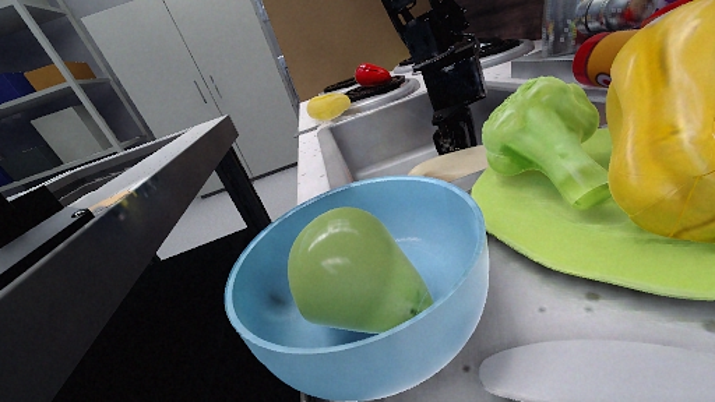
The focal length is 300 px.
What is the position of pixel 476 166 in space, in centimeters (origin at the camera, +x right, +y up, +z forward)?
(9.3, 2.7, 23.3)

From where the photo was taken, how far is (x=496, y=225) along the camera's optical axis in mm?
103

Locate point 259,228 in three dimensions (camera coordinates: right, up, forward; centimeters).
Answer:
(-21.2, -5.9, 64.2)

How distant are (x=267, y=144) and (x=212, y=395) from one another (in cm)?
195.7

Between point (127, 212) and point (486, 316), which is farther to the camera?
point (127, 212)

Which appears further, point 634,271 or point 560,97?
point 560,97

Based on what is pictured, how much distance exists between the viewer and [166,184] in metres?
0.259

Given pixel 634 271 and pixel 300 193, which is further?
pixel 300 193

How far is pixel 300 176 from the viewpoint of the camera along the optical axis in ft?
0.775

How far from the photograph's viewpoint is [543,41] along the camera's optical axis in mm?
256

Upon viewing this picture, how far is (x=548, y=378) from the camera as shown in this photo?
62mm

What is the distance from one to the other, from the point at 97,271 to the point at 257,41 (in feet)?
6.504

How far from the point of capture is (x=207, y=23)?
1.723m

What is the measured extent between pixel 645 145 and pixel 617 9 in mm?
203

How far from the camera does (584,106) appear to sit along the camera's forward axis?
104 millimetres

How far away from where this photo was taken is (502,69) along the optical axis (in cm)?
35.6

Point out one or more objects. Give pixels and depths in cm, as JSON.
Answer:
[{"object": "red chili pepper", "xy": [381, 76], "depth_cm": 38.7}, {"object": "green broccoli", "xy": [522, 120], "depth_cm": 10.3}, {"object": "green toy", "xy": [342, 285], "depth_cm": 7.0}]

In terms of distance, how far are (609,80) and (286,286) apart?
22.4cm
